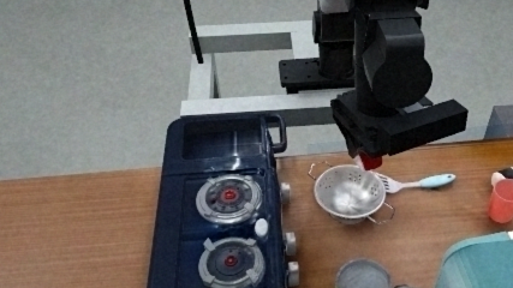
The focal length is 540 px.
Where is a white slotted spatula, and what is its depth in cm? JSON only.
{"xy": [393, 189], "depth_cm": 77.9}
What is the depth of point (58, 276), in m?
0.68
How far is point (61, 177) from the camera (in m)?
0.80
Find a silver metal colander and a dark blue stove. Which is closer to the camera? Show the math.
Silver metal colander: at (346, 196), depth ≈ 76.5 cm
Dark blue stove: at (220, 253), depth ≈ 64.8 cm
Depths: 64.8 < 76.5
Closer: dark blue stove
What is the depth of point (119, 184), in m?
0.79
